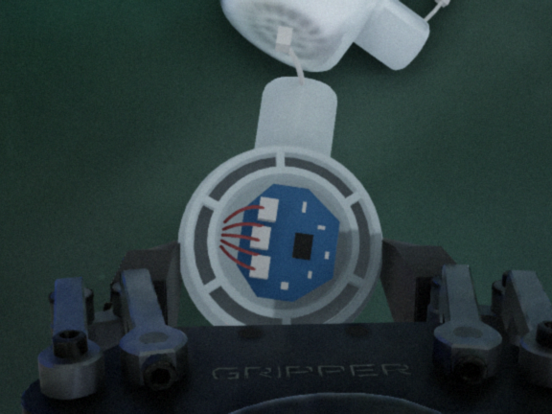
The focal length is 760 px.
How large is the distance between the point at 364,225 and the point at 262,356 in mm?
91

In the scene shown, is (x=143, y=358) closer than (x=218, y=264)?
Yes

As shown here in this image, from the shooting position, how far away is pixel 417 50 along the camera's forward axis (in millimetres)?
309

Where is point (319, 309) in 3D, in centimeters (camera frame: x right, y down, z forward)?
(1.2, 2.8, 20.7)

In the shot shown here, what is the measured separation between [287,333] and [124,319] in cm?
3.7

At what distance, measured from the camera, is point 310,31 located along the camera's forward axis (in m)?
0.283

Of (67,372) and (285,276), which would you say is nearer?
(67,372)

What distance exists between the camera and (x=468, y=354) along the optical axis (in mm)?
120

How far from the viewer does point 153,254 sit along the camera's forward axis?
196 millimetres

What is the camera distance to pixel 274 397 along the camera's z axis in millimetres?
119

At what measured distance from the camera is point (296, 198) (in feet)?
0.703

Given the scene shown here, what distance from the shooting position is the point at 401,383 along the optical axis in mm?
123

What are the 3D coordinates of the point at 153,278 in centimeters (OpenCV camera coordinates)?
(-2.8, 1.7, 17.7)

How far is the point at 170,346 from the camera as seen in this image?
12.2 centimetres

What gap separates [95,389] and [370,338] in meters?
0.050

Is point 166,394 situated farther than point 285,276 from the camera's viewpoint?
No

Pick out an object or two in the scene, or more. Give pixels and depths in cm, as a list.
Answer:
- white housing (297, 238): 21.1 cm
